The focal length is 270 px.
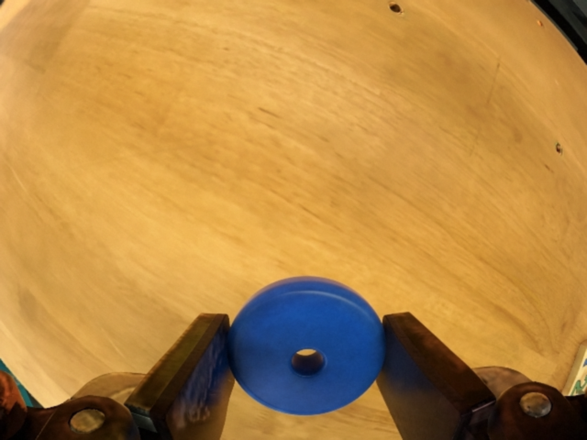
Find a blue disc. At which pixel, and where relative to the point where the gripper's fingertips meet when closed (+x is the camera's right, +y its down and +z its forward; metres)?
(311, 313), offset (0.001, -0.014, -0.010)

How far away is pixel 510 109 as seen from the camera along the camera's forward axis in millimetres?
125

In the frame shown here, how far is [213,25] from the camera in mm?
123

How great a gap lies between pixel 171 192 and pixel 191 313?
6.5cm

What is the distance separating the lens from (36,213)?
0.128 meters

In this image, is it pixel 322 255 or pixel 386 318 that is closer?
pixel 386 318

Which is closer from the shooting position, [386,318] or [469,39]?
[386,318]

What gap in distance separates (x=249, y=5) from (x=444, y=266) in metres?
0.190

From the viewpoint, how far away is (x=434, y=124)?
4.97 inches

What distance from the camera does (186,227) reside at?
0.129m

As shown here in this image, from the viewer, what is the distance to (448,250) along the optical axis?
0.425 feet

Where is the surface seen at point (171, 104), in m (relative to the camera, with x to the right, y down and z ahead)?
(-0.066, -0.063, 0.126)

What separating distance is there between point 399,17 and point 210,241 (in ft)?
0.569

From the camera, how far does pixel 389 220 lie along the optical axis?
129 millimetres

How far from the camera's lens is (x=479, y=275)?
0.130m

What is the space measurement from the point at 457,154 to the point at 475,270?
0.225 feet

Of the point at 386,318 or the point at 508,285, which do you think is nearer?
the point at 386,318

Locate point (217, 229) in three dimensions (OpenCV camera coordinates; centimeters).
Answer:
(-3.8, 0.5, 12.9)
